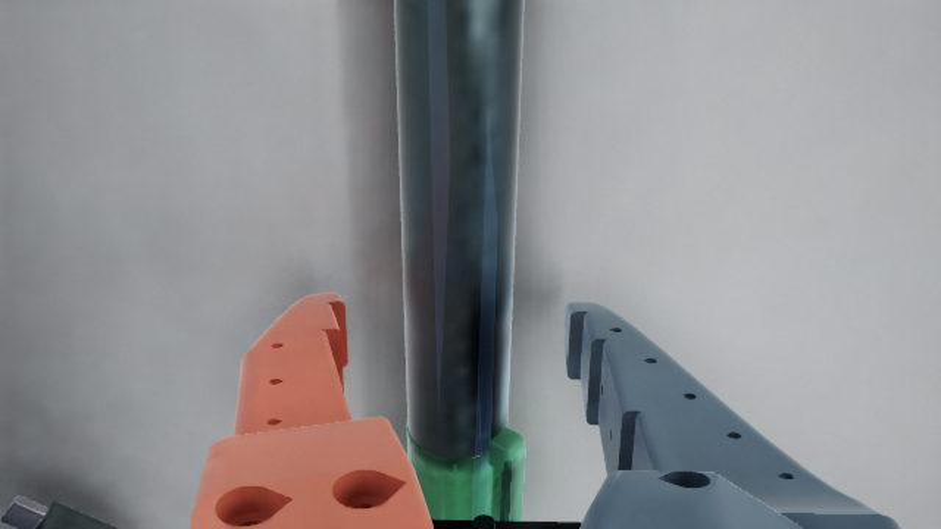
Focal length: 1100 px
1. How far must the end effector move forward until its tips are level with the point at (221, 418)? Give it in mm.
About 13 millimeters.
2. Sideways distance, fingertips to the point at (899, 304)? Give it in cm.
6.9 centimeters right.
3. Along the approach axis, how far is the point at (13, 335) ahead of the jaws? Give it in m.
About 0.010 meters.
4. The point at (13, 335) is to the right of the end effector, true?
No.
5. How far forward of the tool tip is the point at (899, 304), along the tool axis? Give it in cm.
About 0.5 centimeters.
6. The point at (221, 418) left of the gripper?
Yes.
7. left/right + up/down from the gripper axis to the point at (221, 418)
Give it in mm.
45 millimeters left and 28 millimeters down.
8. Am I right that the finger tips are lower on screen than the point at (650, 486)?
No.
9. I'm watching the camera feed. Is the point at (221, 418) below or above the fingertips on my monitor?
Below.
